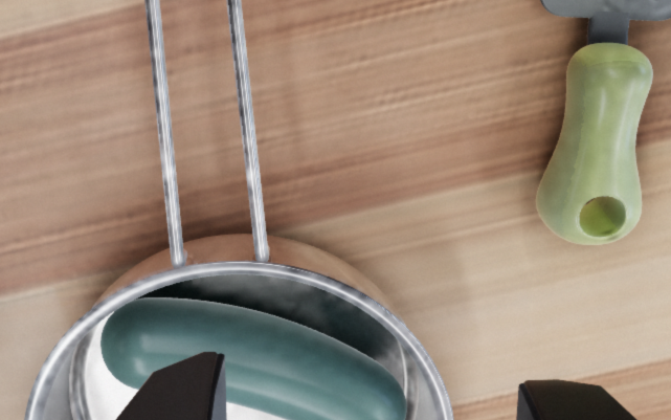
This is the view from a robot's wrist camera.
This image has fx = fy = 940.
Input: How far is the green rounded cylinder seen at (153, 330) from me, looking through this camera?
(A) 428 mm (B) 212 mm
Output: (B)
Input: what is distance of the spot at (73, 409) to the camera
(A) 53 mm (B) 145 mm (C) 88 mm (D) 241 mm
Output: (D)
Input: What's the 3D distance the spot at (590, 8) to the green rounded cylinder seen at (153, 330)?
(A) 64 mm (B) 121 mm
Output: (B)
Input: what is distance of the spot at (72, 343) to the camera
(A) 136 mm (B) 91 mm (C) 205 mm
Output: (C)
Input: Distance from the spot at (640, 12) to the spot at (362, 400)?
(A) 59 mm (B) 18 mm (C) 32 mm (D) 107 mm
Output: (D)
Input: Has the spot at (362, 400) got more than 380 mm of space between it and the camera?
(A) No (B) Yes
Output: (A)
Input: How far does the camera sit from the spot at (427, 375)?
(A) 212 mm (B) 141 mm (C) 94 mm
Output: (A)
